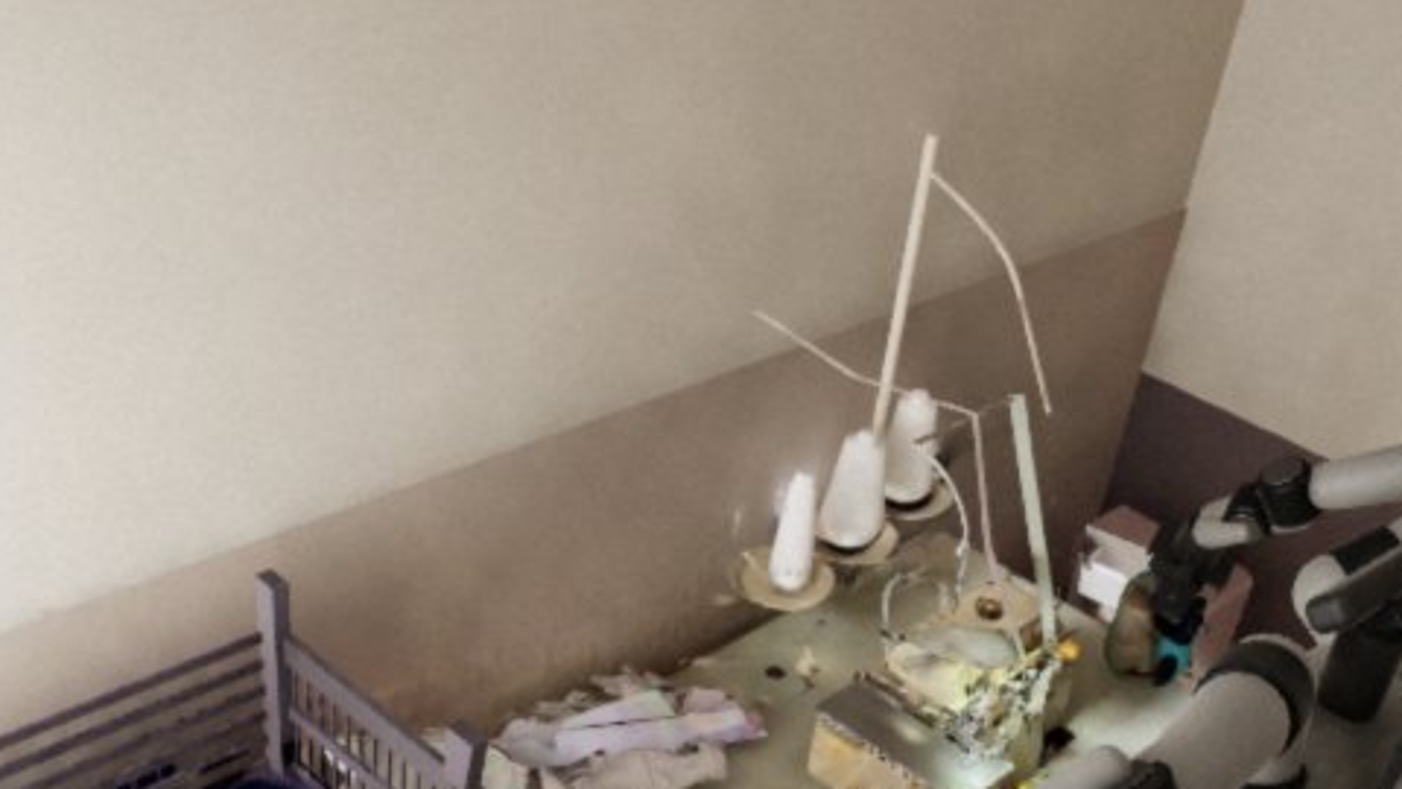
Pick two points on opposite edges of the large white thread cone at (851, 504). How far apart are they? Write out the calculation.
Actual span ≈ 14.5 cm
Edges: (851, 435), (851, 549)
Span in pixels = 549 - 435 = 114 px
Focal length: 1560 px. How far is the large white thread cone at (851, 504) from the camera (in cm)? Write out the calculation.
Distance from the camera = focal length × actual span / span in pixels = 1560 × 14.5 / 114 = 198.4 cm
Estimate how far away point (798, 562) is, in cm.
186.9
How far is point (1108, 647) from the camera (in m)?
2.055
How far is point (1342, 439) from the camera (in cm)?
245.7
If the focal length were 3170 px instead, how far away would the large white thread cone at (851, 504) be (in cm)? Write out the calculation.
Distance from the camera = focal length × actual span / span in pixels = 3170 × 14.5 / 114 = 403.2 cm
